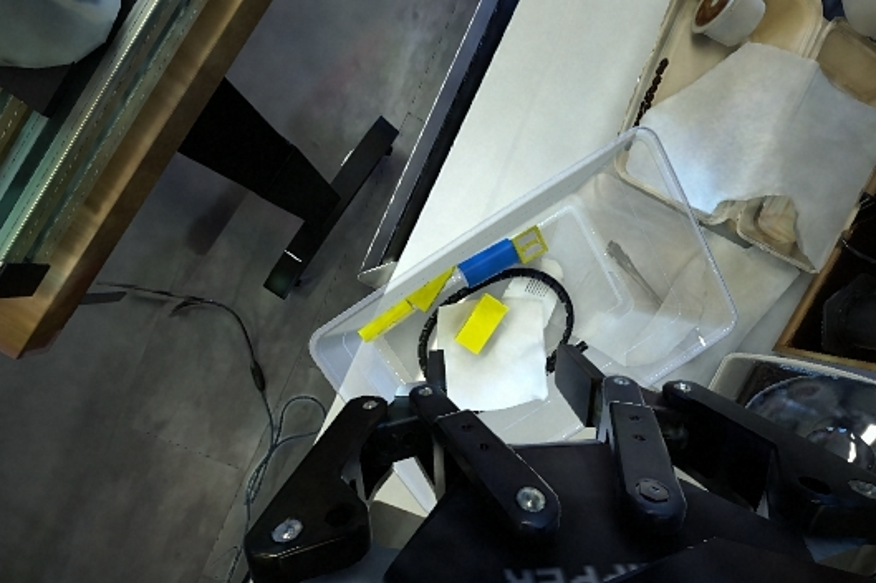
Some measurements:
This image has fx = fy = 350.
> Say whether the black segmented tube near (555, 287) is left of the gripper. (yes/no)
No
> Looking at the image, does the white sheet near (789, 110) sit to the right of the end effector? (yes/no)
Yes
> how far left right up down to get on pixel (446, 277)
The move is 16 millimetres left and 2 millimetres up.
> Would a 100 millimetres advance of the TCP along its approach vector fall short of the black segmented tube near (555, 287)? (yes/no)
Yes
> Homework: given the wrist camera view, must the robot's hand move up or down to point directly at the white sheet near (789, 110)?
Shift up.
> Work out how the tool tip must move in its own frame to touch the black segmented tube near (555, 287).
Using the gripper's own axes, the move from the fingertips to the black segmented tube near (555, 287) is 106 millimetres right, 14 millimetres down and 221 millimetres forward.
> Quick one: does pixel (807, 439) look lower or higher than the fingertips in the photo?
In the photo, pixel (807, 439) appears lower than the fingertips.
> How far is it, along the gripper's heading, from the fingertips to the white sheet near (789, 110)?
I'd say 234 millimetres.
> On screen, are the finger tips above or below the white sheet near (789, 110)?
In the image, the finger tips are below the white sheet near (789, 110).
